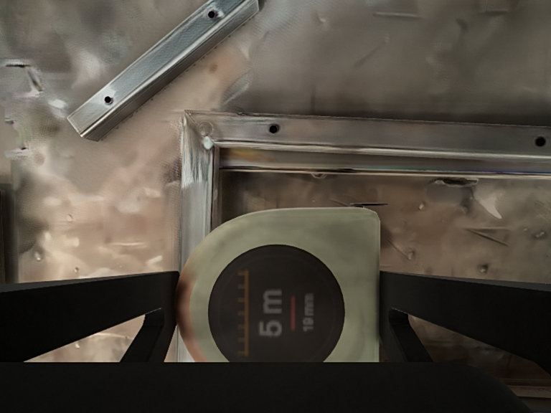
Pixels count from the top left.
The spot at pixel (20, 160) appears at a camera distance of 178 mm.
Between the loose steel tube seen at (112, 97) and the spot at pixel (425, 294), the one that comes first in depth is the spot at pixel (425, 294).
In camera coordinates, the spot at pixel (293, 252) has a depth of 85 mm.
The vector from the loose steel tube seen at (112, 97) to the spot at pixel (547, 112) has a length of 257 mm.
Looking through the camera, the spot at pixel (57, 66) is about 175 mm away.
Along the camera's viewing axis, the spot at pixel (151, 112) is 175 mm out.
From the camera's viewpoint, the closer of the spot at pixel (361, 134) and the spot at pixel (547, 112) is the spot at pixel (361, 134).
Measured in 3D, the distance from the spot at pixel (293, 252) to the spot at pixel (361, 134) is 79 mm.
